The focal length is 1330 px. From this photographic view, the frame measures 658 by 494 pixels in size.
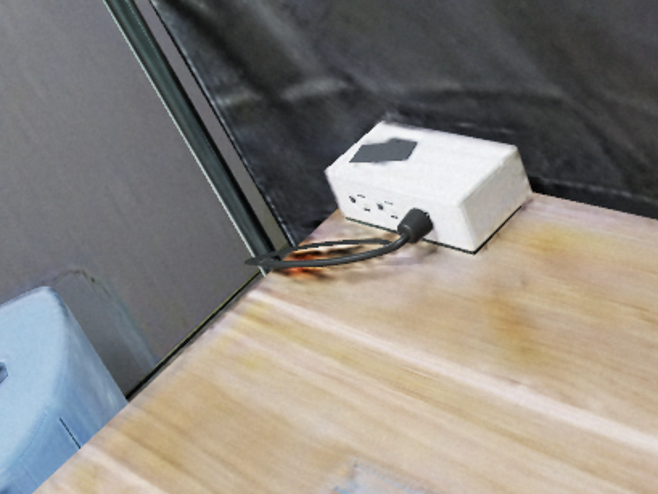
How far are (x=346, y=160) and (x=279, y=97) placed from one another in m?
0.131

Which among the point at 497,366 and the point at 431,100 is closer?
the point at 497,366

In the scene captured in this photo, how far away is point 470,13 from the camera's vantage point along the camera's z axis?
2.994 feet

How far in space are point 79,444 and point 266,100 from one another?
2.927 ft

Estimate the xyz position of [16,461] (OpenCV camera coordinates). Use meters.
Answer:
(-0.408, 0.280, 1.754)

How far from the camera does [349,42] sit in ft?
3.283

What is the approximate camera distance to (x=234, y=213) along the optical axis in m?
1.201

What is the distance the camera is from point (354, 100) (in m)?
1.066

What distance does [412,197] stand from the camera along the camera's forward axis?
947 mm

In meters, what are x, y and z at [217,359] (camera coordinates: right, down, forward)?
(-0.080, 0.081, 0.960)

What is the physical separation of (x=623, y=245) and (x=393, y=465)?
0.729 ft

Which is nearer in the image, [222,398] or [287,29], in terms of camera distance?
[222,398]

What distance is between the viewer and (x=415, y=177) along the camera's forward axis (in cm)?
95.9

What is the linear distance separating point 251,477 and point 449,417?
5.22 inches

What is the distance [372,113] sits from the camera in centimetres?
107.1

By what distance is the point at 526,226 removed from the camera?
0.947m

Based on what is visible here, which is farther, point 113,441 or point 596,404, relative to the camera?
point 113,441
